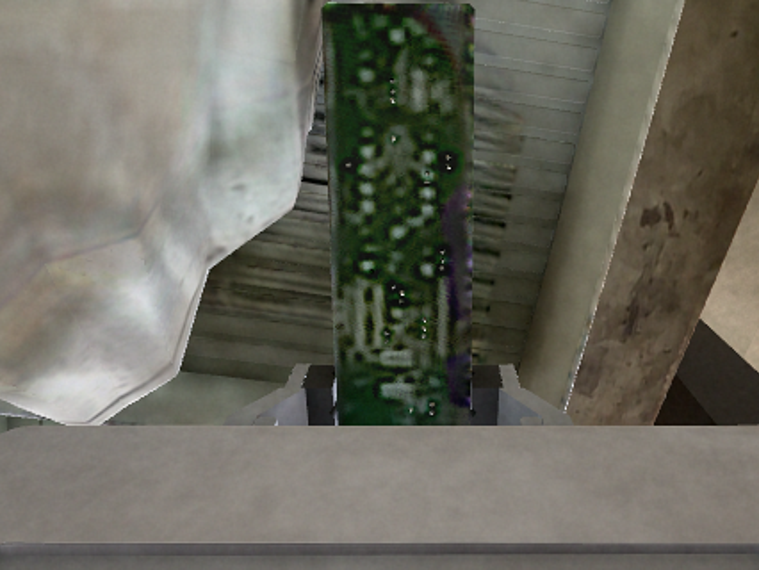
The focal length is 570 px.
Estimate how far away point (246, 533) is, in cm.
10.5
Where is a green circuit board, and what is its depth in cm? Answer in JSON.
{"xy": [396, 285], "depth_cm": 17.0}
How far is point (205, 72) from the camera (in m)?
0.156
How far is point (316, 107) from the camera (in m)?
0.216
